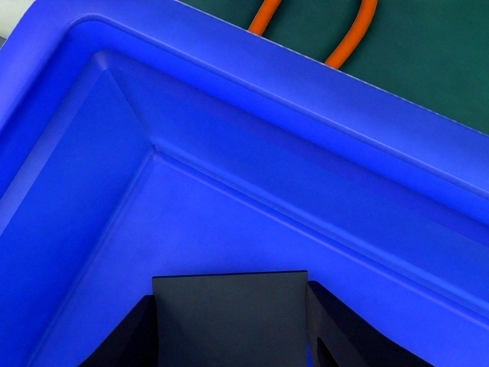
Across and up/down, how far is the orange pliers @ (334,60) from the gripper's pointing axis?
4.2 cm to the right, 5.8 cm up.
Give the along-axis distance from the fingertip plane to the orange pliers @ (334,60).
6.6 cm.
